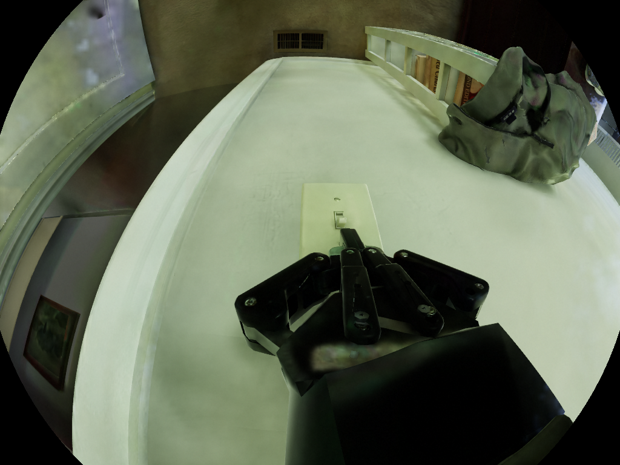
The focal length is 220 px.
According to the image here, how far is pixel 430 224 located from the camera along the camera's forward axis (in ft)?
0.752

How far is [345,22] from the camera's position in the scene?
785 millimetres

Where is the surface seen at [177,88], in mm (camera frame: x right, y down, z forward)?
(-821, -888, 1012)

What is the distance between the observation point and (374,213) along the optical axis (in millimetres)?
231

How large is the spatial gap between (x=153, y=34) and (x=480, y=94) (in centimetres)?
155.7

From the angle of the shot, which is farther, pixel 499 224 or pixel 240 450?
pixel 499 224

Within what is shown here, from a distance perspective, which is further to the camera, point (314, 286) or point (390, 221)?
point (390, 221)

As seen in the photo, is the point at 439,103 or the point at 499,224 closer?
the point at 499,224

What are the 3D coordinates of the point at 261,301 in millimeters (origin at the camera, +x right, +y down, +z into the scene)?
(-20, 29, 88)

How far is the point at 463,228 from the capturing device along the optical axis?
227mm

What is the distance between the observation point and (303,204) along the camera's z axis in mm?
237

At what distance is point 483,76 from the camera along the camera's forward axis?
23.5cm

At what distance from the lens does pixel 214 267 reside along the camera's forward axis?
0.630 feet

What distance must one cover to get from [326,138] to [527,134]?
38.1cm

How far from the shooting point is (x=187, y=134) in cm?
128.1

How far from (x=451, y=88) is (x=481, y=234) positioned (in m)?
0.401

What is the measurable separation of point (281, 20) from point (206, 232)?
4.000ft
